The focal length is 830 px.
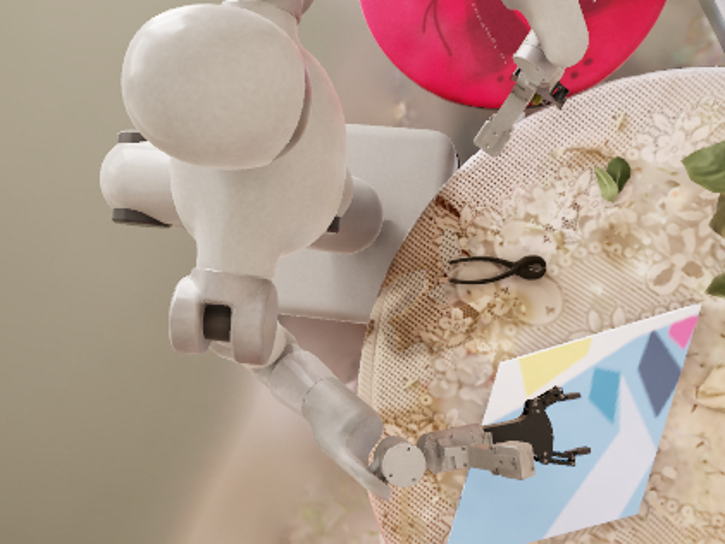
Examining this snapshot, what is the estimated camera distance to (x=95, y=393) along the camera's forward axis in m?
2.38

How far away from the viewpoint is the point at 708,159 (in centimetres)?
123.1

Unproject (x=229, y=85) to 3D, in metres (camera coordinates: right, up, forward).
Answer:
(-0.116, 0.163, 0.734)

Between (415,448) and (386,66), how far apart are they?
1449mm

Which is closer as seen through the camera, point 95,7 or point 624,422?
point 624,422

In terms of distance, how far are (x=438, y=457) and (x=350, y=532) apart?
4.088ft

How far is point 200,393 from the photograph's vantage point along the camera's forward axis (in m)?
2.33

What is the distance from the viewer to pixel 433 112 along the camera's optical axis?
2.27 metres

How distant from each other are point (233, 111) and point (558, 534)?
931 millimetres

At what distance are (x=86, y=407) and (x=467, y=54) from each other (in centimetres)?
155.8

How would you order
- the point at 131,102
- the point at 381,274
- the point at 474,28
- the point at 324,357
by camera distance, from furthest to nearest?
the point at 324,357, the point at 381,274, the point at 474,28, the point at 131,102

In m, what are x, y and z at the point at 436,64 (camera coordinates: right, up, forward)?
(0.127, 0.356, 1.450)

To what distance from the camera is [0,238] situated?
245.1 centimetres

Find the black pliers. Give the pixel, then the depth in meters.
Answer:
(527, 272), 1.385 meters

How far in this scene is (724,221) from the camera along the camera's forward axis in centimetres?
117.9

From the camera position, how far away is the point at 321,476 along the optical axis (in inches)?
89.34

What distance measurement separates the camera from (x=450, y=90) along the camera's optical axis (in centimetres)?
144.4

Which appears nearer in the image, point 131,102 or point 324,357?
point 131,102
